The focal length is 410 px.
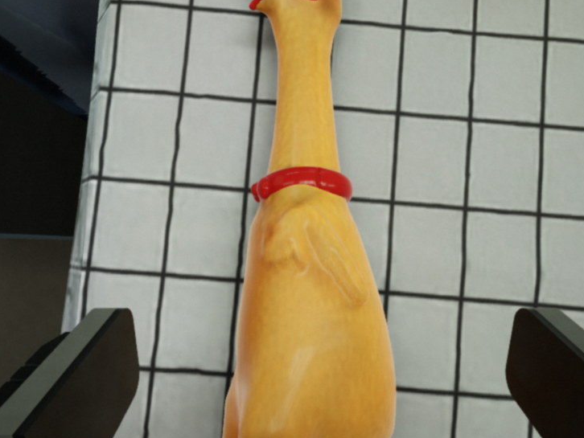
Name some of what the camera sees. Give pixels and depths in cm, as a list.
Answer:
- orange rubber chicken [296,367]: 13.3 cm

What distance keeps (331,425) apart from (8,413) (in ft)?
0.341

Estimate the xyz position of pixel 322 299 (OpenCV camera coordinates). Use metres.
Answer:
(0.010, 0.028, 0.142)

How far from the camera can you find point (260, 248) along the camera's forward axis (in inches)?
6.20

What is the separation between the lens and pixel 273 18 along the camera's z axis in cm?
19.2

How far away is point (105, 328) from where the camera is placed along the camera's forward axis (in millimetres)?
80

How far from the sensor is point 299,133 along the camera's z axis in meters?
0.172

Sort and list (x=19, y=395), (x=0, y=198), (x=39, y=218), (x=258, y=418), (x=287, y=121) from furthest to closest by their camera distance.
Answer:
1. (x=39, y=218)
2. (x=0, y=198)
3. (x=287, y=121)
4. (x=258, y=418)
5. (x=19, y=395)

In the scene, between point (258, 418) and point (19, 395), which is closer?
point (19, 395)

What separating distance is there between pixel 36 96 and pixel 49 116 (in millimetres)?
27

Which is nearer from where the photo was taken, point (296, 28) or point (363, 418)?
point (363, 418)

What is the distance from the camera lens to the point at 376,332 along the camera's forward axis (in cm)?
15.2

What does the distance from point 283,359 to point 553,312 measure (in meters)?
0.080

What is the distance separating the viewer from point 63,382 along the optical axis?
0.065 meters

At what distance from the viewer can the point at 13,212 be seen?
38.6cm

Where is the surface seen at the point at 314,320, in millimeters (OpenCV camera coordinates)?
(8, 34, 139)

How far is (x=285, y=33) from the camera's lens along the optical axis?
187 mm

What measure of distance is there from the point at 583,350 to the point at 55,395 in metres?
0.088
